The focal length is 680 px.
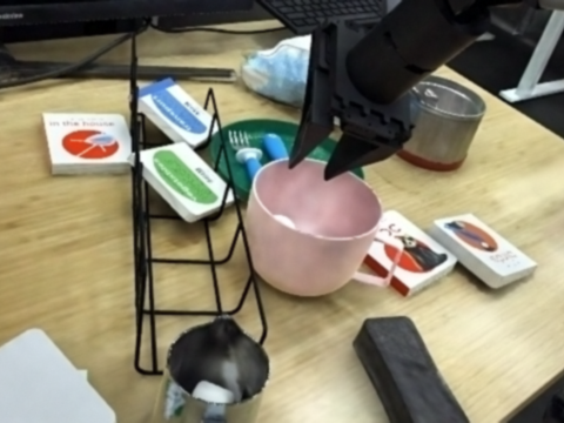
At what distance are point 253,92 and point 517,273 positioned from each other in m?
0.445

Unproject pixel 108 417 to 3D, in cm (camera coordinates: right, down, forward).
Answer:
(-11.3, 13.5, 45.1)

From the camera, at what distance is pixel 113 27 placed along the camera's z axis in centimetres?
199.7

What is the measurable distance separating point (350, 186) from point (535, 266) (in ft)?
0.798

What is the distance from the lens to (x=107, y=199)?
0.704 meters

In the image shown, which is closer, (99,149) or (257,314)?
(257,314)

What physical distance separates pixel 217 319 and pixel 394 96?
222mm

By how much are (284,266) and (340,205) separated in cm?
11.9

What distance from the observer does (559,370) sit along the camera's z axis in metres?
0.650

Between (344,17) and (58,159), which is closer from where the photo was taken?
(58,159)

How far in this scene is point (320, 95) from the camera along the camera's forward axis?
554mm

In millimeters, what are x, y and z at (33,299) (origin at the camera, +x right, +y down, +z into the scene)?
(-207, 73, 577)

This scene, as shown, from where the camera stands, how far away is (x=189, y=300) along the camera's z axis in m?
0.616

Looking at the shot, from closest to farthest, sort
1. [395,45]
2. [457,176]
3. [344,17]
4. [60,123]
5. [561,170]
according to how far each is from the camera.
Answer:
[395,45]
[60,123]
[457,176]
[561,170]
[344,17]

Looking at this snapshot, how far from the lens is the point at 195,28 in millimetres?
1070

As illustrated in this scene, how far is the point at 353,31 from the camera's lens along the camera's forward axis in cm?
56.6

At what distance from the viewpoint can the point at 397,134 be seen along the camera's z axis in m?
0.561

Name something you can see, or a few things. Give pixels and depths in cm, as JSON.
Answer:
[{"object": "dark rounded rectangular block", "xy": [375, 347], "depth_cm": 58.0}, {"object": "pink cup", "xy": [331, 226], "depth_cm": 71.2}, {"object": "black wire rack", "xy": [141, 226], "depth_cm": 51.1}, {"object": "white board book", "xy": [98, 153], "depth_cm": 73.9}, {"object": "blue fork", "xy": [253, 158], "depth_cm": 79.0}]
